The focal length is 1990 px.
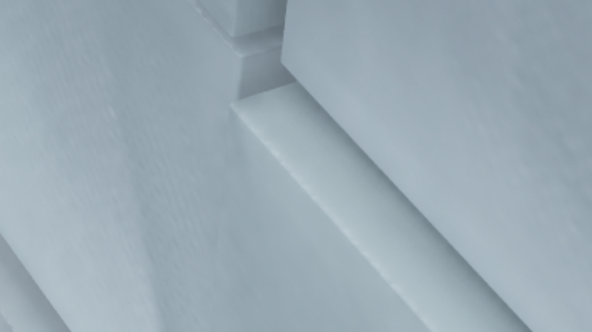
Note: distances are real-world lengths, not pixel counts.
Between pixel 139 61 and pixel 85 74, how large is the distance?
0.03m

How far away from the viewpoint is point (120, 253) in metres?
0.48

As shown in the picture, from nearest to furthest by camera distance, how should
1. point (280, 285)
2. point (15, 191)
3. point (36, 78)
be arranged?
point (280, 285) < point (36, 78) < point (15, 191)

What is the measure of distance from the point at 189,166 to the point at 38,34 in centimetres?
7.4

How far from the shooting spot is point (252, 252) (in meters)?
0.39

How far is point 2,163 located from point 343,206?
0.624 ft

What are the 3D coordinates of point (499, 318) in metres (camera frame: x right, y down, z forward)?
(0.035, 0.026, 0.345)

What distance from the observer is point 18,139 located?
1.692 ft

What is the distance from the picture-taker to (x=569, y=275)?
0.32m

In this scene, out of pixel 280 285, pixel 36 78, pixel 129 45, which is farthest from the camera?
pixel 36 78

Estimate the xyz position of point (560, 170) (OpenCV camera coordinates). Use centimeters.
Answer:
(4.2, 0.1, 31.5)

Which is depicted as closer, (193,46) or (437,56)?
(437,56)

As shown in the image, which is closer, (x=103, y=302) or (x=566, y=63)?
(x=566, y=63)

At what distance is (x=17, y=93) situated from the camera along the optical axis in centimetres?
50.7

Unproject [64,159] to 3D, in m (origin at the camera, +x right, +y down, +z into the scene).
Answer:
(-0.057, -0.002, 0.492)

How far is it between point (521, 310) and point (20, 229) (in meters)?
0.23

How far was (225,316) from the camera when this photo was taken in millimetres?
414

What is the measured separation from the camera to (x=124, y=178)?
462 mm

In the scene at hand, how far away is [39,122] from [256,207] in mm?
127

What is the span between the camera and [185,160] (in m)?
0.43

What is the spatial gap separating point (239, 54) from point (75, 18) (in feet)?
0.26

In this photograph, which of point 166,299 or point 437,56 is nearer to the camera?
point 437,56

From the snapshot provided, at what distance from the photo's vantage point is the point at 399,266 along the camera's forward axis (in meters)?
0.35
